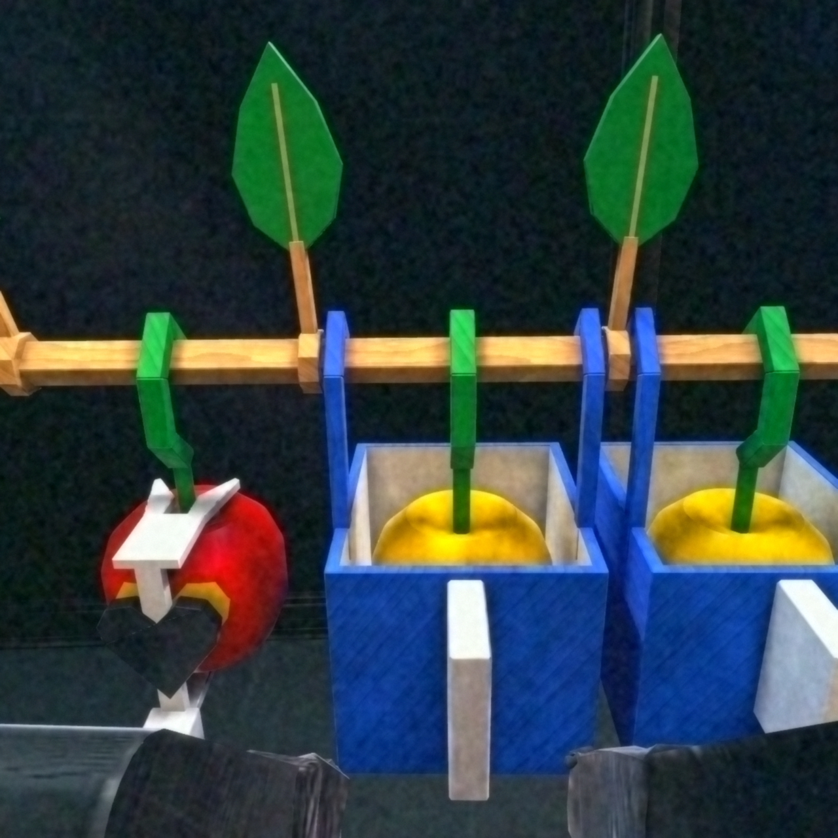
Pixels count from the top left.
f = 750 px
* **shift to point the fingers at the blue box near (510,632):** 0.014 metres right and 0.015 metres up
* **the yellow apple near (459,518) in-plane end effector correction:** 0.004 metres right and 0.039 metres up
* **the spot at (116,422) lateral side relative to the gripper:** left
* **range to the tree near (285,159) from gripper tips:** 0.125 metres
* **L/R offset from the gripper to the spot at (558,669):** 0.025 metres right
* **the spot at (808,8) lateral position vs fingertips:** 0.179 metres right
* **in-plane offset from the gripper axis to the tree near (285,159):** 0.035 metres left and 0.117 metres up
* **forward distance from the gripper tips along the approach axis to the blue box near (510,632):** 0.045 metres
